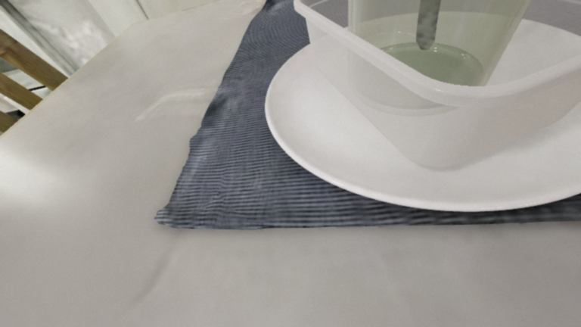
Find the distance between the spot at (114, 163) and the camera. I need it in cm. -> 19.2
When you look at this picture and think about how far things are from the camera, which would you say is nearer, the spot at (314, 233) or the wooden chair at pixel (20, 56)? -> spot at (314, 233)
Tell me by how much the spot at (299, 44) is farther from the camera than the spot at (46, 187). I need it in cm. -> 7.2
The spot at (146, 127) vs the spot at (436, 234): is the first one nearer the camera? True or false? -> False.
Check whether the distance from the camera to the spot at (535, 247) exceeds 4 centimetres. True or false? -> True.
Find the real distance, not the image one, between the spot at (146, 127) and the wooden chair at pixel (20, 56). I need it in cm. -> 41.6
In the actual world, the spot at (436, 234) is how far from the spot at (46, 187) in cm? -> 29.3
